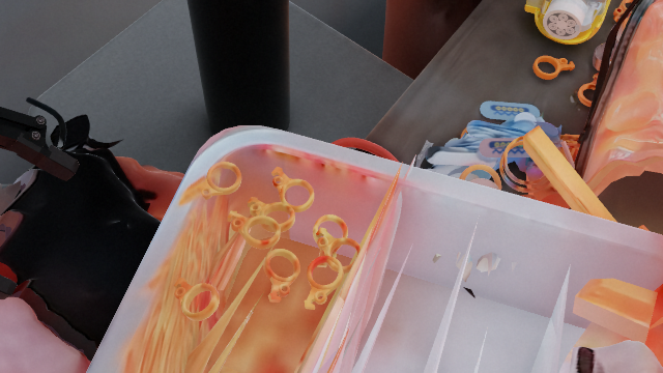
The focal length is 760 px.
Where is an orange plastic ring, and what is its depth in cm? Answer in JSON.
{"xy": [561, 63], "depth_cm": 69.4}
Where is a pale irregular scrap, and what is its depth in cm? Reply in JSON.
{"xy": [490, 259], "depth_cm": 54.4}
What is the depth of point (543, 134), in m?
0.586
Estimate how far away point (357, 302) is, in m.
0.526
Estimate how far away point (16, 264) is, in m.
0.677
